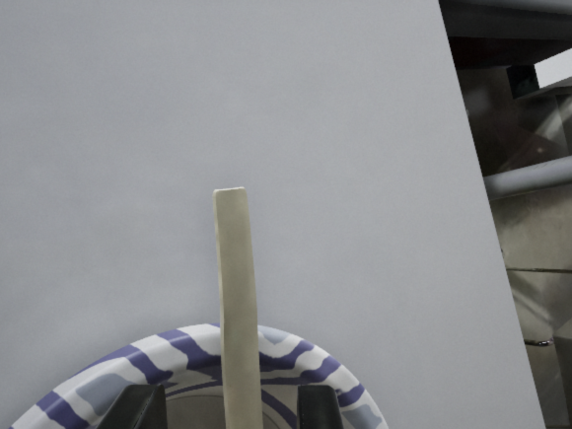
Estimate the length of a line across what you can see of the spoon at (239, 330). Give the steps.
Actual size ≈ 1.1 cm
Edges: (219, 331), (257, 330)
Apparent size = √((257 - 219)² + (331 - 330)²) = 38 px
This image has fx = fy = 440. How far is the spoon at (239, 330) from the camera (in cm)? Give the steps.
Depth = focal length × actual size / apparent size = 440 × 1.1 / 38 = 12.7 cm
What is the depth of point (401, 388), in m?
0.215
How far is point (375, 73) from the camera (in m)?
0.232
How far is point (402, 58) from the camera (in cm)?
24.6
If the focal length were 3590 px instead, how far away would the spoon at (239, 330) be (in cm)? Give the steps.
Depth = focal length × actual size / apparent size = 3590 × 1.1 / 38 = 103.9 cm
